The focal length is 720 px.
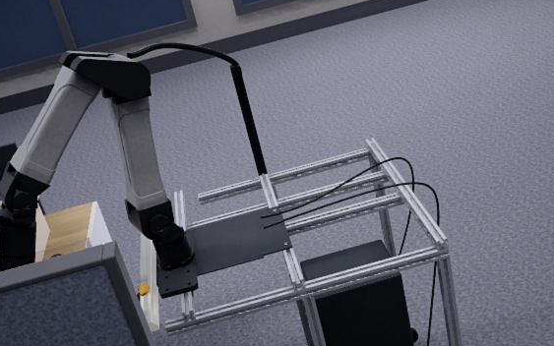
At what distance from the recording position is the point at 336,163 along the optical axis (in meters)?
1.65

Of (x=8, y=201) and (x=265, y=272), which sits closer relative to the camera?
(x=8, y=201)

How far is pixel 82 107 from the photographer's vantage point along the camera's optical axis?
1147 mm

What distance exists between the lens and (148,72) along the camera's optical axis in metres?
1.17

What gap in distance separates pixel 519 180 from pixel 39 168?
1.82m

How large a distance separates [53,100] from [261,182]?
561mm

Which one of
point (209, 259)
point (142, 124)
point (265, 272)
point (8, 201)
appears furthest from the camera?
point (265, 272)

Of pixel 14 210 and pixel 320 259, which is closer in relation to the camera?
pixel 14 210

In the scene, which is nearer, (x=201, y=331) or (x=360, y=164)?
(x=201, y=331)

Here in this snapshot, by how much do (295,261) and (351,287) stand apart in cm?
35.6

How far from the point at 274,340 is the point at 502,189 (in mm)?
981

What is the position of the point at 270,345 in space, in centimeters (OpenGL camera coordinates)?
(-1.9, -48.2, -202.0)

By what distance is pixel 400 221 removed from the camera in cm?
242.8

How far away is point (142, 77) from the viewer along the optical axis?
3.824 feet

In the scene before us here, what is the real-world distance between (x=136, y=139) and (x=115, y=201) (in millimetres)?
1893

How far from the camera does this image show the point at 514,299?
196.5cm

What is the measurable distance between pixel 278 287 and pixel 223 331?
0.24 m

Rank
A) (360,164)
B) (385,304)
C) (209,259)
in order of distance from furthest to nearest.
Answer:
(360,164) > (385,304) > (209,259)

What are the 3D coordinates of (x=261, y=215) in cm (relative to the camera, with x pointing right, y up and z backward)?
(-3.1, -8.5, -144.1)

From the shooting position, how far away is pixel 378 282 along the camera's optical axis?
1.59 meters

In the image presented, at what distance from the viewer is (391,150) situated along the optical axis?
289.8cm

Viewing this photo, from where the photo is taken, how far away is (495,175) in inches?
100.56

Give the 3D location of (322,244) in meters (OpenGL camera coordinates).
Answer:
(0.151, -0.238, -2.412)
